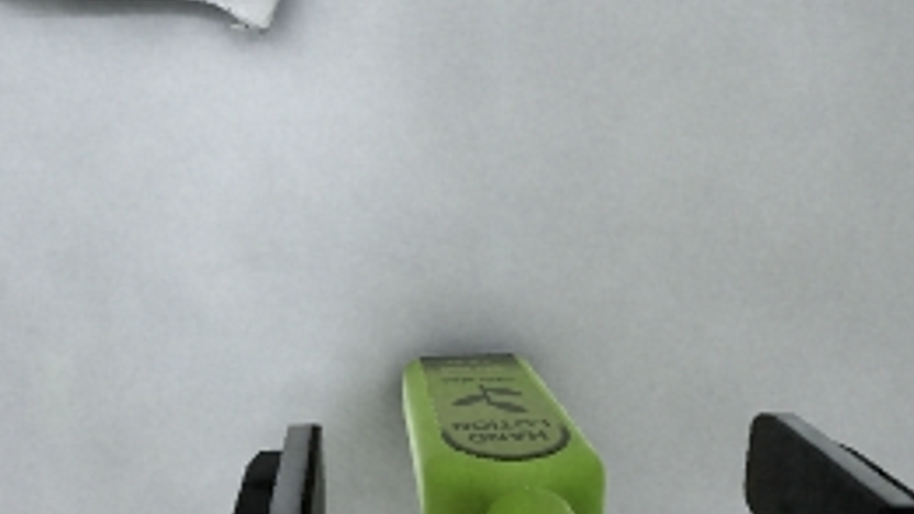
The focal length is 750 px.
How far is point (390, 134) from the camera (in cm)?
23.1
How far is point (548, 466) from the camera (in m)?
0.163
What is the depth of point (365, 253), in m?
0.240
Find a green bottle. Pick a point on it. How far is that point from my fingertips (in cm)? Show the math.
Where the fingertips would meet: pixel (520, 437), depth ≈ 16.5 cm
Green bottle: pixel (460, 407), depth ≈ 19.8 cm
Forward = object depth − fingertip depth = 19.8 − 16.5 = 3.3 cm
Right of the fingertips ≈ -0.8 cm
Down from the fingertips ≈ -0.2 cm
Straight-line distance = √(forward² + right² + down²) = √(3.3² + (-0.8)² + (-0.2)²) = 3.4 cm
